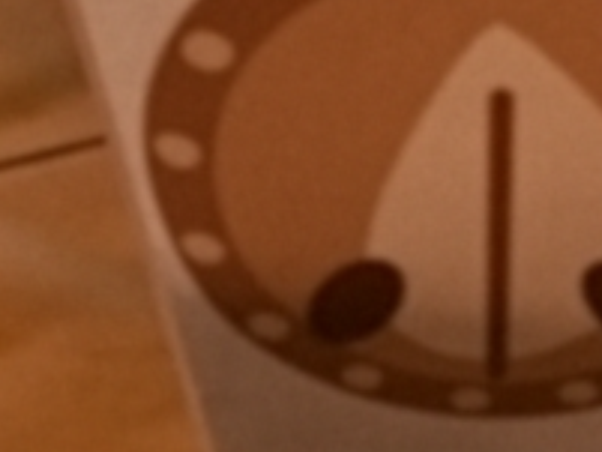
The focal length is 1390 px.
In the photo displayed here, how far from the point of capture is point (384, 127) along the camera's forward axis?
0.09 metres

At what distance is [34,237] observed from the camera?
0.645 ft

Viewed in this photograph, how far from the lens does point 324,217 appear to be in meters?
0.10

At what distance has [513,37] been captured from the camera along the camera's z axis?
0.278 feet

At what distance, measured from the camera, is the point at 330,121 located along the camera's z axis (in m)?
0.09

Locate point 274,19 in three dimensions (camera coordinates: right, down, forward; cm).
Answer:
(-0.2, -1.3, 8.6)

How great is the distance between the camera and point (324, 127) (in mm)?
93

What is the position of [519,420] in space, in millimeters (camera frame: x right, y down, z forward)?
(18, 16, 116)

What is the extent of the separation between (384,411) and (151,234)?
0.03 meters

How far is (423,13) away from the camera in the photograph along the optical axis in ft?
0.28

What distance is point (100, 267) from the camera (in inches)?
7.88

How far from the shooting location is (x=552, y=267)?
0.10 m

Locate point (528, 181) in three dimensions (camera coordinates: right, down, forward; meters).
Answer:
(0.015, -0.003, 0.094)
